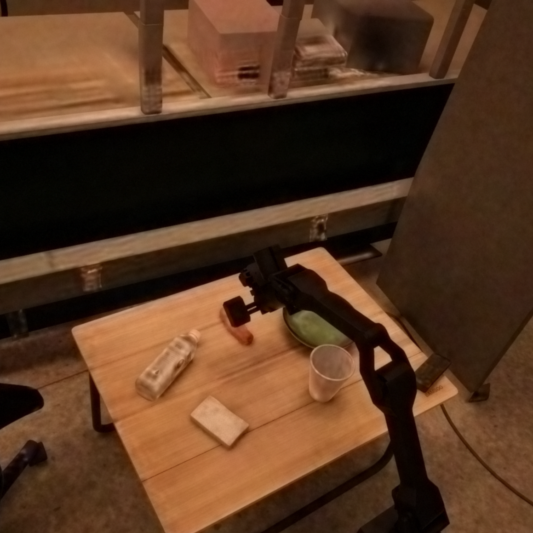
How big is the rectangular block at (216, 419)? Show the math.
Physical size ≈ 11.7 cm
Endpoints: (198, 405), (239, 437)
Apparent size = √((239 - 198)² + (437 - 405)²) = 52 px
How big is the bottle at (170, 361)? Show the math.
Physical size ≈ 19.5 cm
Endpoints: (140, 395), (194, 336)
Apparent size = √((194 - 140)² + (395 - 336)²) = 80 px
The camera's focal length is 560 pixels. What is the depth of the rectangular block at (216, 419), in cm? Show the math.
Distance from the camera = focal length × physical size / apparent size = 560 × 11.7 / 52 = 126.0 cm
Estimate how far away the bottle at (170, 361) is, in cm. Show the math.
Distance from the camera = focal length × physical size / apparent size = 560 × 19.5 / 80 = 136.5 cm
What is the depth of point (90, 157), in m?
1.567
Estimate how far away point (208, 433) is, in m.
1.215
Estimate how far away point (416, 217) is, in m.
1.828
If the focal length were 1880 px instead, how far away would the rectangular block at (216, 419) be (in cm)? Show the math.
Distance from the camera = focal length × physical size / apparent size = 1880 × 11.7 / 52 = 423.0 cm
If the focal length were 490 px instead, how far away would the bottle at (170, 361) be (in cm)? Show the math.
Distance from the camera = focal length × physical size / apparent size = 490 × 19.5 / 80 = 119.4 cm
